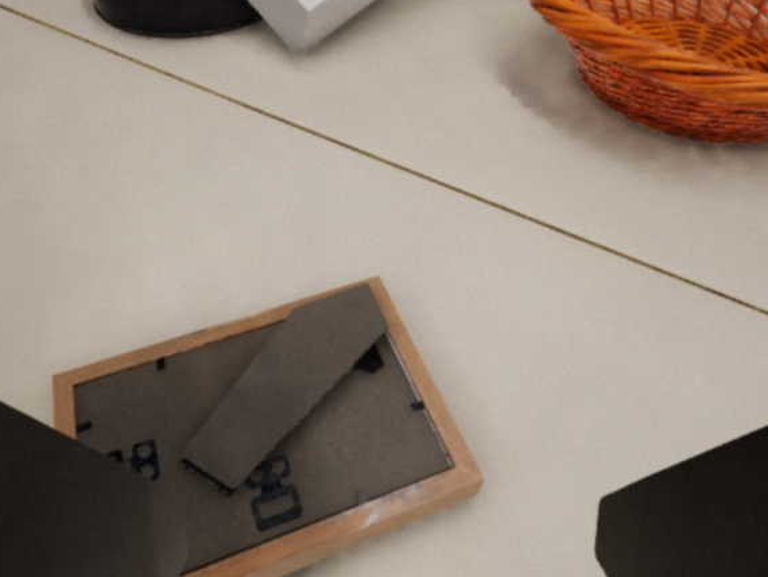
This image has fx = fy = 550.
How far left/right must the TCP travel to sit in line with the spot at pixel (473,309)? No need to be exact. Right: 0.06 m
Would a 0.59 m advance of the TCP along its approach vector fall short of the spot at pixel (235,270)? Write 1 for yes and 0 for no. 0
to point at the spot at pixel (235,270) how must the gripper move in left right and up down
No need to be exact. Left: 0.09 m, up: 0.00 m
